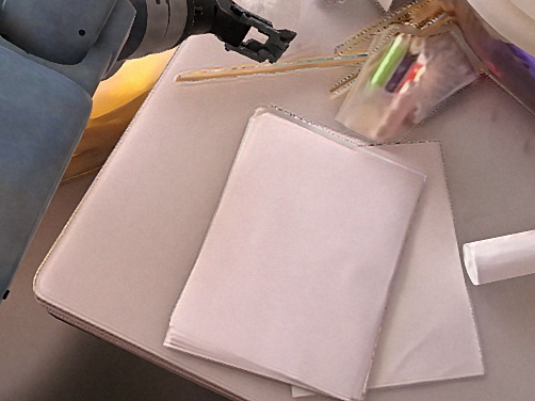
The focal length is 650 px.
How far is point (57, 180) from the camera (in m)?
0.350
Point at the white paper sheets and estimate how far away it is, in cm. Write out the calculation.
Location: (282, 284)
Edge pixels: (261, 374), (332, 140)
Size in the image = √((332 − 261)² + (374 − 140)²) = 245 px
Actual size ≈ 24.5 cm
Distance = focal length × actual size ÷ size in the image = 650 × 24.5 ÷ 245 = 65.0 cm
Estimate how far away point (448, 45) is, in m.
0.741
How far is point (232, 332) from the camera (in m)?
0.614
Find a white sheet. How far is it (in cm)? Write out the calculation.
Location: (433, 305)
Edge pixels: (408, 144), (423, 382)
Size in the image = √((423 − 408)² + (382 − 144)²) = 238 px
Actual size ≈ 24.3 cm
Distance = focal length × actual size ÷ size in the image = 650 × 24.3 ÷ 238 = 66.4 cm
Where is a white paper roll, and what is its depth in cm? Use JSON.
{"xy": [509, 247], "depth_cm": 64.4}
